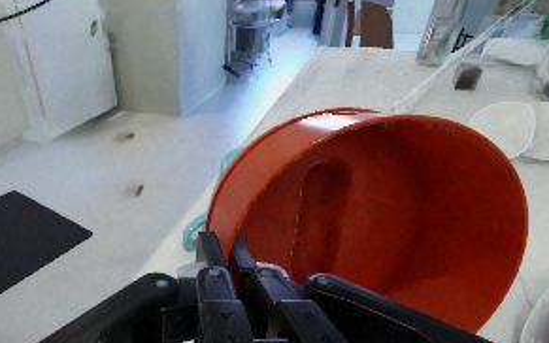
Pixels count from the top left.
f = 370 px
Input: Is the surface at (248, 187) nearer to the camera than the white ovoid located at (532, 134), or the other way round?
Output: The closer one is the surface at (248, 187).
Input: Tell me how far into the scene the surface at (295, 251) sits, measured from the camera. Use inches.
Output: Roughly 8.8 inches from the viewpoint.
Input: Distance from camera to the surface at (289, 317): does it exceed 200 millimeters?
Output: No
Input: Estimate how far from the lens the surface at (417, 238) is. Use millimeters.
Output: 228 millimeters.
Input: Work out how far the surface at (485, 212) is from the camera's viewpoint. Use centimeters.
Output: About 18.7 centimeters.
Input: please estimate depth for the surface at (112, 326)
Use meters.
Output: I'd estimate 0.083 meters.
